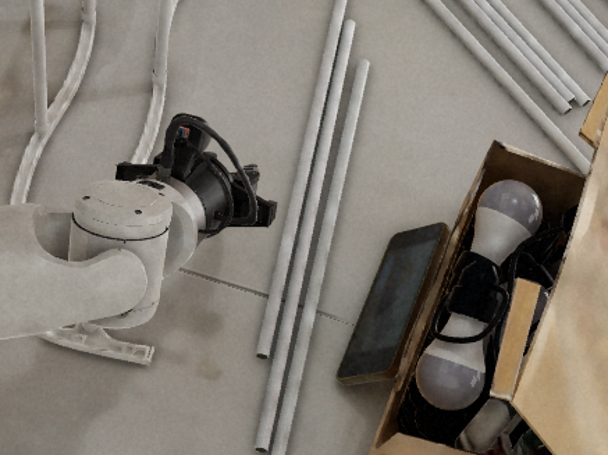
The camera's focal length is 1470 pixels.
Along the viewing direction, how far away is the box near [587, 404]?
114 centimeters
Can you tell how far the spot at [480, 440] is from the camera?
128 centimeters
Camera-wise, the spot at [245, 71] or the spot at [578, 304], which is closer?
the spot at [578, 304]
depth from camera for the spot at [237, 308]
140 centimeters
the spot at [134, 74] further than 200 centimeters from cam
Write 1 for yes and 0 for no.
0
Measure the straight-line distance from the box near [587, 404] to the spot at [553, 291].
10 centimeters
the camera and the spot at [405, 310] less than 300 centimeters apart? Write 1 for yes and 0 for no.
1
